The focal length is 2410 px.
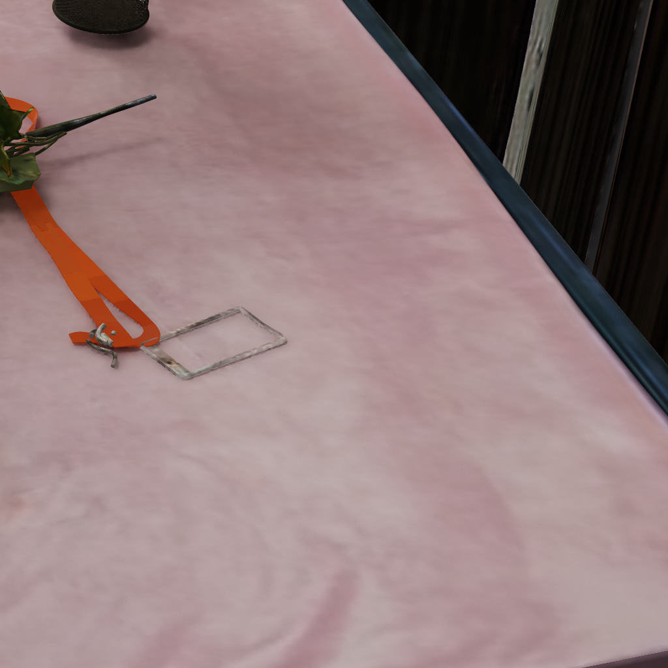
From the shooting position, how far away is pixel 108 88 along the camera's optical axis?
2.029 m

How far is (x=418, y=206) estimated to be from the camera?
6.261 feet

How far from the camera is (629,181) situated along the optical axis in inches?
90.11

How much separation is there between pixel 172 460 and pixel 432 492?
6.80 inches

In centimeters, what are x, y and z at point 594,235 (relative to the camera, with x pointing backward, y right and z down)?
(-234.7, 25.4, -9.6)

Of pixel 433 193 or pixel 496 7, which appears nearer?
pixel 433 193

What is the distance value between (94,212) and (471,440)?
0.382m

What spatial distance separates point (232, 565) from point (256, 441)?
137 mm

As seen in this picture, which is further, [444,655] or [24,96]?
[24,96]

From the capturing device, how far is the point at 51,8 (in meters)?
2.145

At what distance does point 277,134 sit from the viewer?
199.3 cm

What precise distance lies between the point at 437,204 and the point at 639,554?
0.443 metres

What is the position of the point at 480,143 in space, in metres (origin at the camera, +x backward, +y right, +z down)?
(-2.025, 0.123, -0.160)

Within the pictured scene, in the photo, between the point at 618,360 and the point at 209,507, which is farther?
the point at 618,360

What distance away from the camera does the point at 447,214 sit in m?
1.899

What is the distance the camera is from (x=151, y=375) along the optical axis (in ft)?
5.487

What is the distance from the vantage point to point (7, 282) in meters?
1.753
